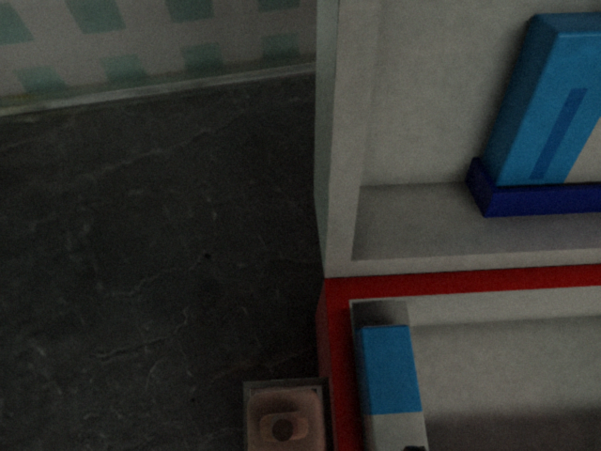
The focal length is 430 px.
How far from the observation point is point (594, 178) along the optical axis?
0.581 ft

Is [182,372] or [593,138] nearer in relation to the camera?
[593,138]

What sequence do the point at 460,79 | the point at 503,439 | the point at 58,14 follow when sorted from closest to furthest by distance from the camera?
1. the point at 460,79
2. the point at 503,439
3. the point at 58,14

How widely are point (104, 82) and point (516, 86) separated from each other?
11.69 inches

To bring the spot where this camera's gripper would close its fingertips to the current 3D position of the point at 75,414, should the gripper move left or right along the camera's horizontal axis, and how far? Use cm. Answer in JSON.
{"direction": "left", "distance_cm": 11.8}

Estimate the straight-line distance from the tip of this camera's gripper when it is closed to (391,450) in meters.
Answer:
0.055

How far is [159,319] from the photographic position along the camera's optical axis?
241 mm

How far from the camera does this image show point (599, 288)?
0.173m

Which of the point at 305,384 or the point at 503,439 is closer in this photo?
the point at 305,384

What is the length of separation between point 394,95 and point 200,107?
17.3 cm

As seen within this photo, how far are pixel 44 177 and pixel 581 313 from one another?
32.7cm

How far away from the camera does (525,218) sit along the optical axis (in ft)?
0.590

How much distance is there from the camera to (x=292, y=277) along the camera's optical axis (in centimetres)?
25.1

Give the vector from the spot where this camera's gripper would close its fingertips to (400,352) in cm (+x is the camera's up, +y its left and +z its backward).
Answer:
(1.2, -3.4, -5.6)

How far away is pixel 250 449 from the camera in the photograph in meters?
0.145

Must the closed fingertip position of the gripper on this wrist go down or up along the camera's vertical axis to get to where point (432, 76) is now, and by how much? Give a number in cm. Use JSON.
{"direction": "up", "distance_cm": 11.1}

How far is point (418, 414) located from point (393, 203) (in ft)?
0.280

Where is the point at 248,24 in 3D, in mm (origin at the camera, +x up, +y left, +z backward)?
(145, 38, -310)

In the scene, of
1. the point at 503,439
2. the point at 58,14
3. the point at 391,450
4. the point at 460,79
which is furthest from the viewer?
the point at 58,14

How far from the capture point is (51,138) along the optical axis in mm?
286

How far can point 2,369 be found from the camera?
0.230 m

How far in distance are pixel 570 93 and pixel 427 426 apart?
0.163 metres

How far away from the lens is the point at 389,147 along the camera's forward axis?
181 mm

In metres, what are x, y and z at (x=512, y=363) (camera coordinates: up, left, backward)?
(-0.073, -0.112, -0.227)

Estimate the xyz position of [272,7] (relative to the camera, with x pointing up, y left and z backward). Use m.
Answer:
(0.153, 0.019, -0.301)

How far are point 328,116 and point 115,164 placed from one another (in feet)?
0.649

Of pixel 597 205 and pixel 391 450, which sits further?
pixel 597 205
